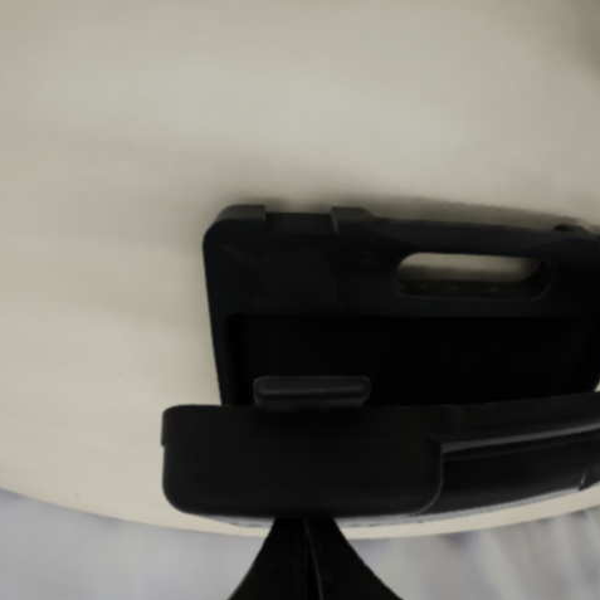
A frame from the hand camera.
Up or down in image to aim the jaws at the spot at pixel (277, 318) = Up.
